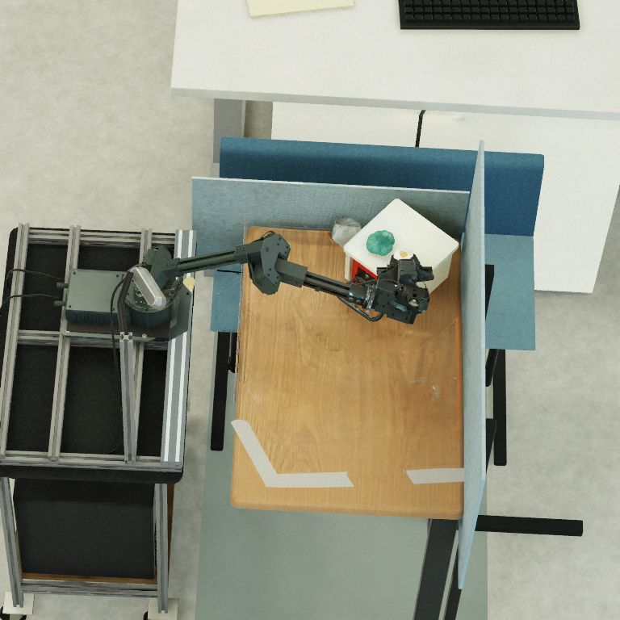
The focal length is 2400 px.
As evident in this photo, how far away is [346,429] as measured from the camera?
4.309 m

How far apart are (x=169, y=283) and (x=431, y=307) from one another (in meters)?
0.495

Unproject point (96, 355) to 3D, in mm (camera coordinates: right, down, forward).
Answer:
(-393, 84, 4420)

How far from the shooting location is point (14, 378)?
4385 millimetres

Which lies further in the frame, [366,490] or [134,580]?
[134,580]

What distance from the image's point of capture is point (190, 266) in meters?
4.249

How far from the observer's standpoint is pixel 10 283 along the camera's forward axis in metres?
4.499

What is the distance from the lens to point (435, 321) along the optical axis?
14.583 ft

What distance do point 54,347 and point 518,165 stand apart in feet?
3.211

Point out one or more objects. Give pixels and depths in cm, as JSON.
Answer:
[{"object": "green broccoli", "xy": [382, 246], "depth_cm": 437.5}]

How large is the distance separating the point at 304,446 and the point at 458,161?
2.382 feet

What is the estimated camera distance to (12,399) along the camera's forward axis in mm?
4360

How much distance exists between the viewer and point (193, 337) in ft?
17.102

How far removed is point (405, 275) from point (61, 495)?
0.772 m

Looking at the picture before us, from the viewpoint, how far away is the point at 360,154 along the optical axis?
15.336ft

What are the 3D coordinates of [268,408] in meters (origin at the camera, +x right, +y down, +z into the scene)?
(-0.075, 0.177, 4.326)

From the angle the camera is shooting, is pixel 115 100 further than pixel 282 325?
Yes

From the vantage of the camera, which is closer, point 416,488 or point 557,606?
point 416,488
